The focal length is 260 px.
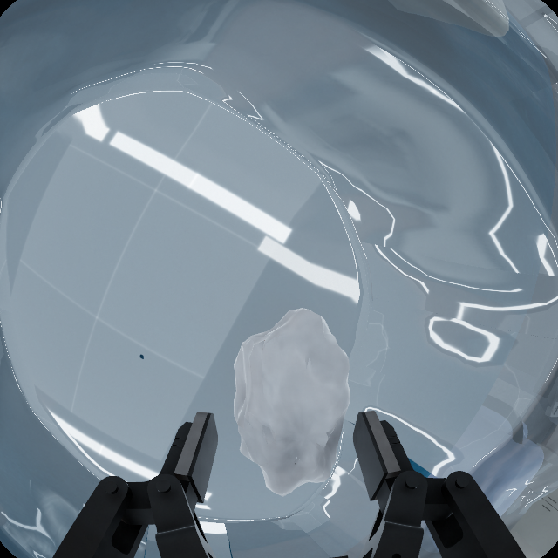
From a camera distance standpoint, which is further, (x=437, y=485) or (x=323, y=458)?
(x=323, y=458)

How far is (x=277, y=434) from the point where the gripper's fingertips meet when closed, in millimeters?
26

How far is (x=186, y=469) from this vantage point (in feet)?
0.235

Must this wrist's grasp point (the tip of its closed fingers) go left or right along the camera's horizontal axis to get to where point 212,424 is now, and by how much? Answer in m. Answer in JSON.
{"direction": "left", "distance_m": 0.033}

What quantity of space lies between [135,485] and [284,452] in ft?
0.194

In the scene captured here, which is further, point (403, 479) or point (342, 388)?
point (342, 388)

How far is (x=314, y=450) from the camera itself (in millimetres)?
88

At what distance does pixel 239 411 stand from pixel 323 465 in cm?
4.3

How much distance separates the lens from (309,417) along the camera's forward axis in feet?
0.297

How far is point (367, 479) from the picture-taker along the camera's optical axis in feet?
0.269

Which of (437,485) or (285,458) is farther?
(285,458)

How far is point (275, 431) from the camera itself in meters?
0.084

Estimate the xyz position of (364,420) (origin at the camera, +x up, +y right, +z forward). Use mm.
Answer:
(-60, 36, 97)

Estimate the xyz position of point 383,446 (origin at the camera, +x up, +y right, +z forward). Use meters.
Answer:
(-0.064, 0.040, 0.081)

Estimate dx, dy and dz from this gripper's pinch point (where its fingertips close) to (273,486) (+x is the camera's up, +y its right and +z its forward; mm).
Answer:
(-21, -6, -17)

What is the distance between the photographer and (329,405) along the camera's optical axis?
3.54 inches

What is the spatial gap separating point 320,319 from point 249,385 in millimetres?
38

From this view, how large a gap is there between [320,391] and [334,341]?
0.073ft

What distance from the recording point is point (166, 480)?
0.207 ft

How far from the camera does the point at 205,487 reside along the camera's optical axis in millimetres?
80

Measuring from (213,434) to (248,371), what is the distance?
0.135 ft

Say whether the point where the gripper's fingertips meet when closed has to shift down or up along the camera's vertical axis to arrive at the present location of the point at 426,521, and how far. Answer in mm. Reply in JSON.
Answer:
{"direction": "down", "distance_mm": 24}

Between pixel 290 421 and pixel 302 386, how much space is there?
1.5 centimetres

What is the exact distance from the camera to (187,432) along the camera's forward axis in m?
0.094

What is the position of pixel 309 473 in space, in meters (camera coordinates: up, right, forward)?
(-0.085, 0.013, 0.093)
